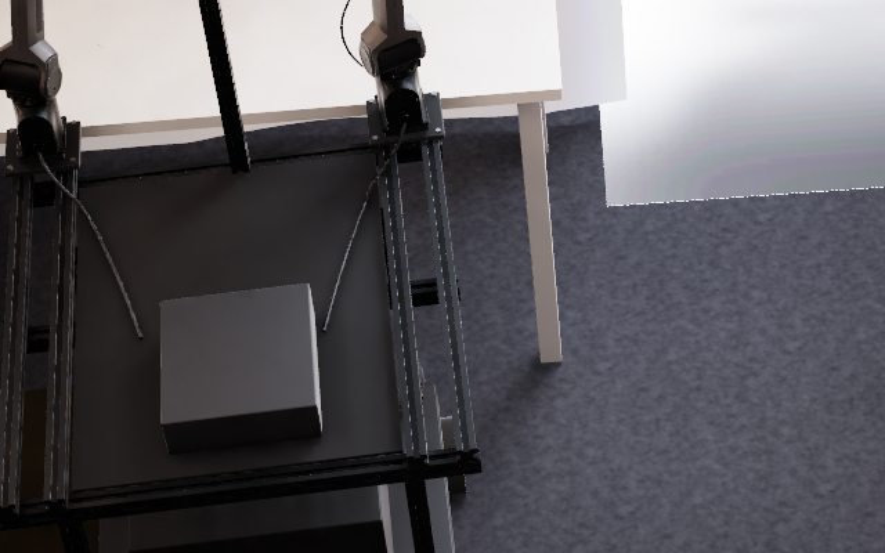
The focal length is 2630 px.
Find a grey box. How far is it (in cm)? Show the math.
Position in the image: (217, 368)
Endpoints: (160, 378), (317, 359)
Span in the image = sqrt((317 - 160)^2 + (378 - 359)^2) = 158 px
True span ≈ 23.5 cm
Distance from the camera = focal length * true span / span in the image = 2630 * 23.5 / 158 = 391.2 cm
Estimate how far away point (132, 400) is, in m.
3.97
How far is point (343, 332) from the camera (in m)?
4.04
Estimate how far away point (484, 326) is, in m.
5.02
